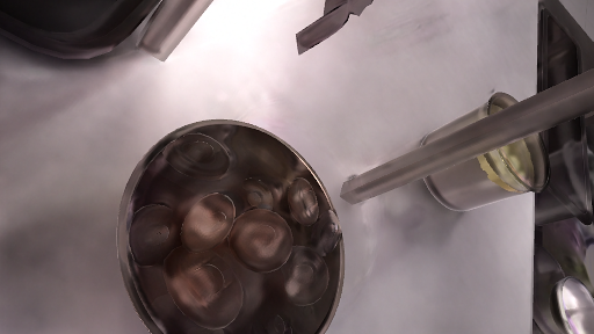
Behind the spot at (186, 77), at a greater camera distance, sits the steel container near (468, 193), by 13.2 cm.
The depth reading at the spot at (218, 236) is 31.0 cm.
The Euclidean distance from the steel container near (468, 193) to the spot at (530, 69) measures 49.0 cm.
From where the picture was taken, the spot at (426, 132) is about 66.9 cm away.
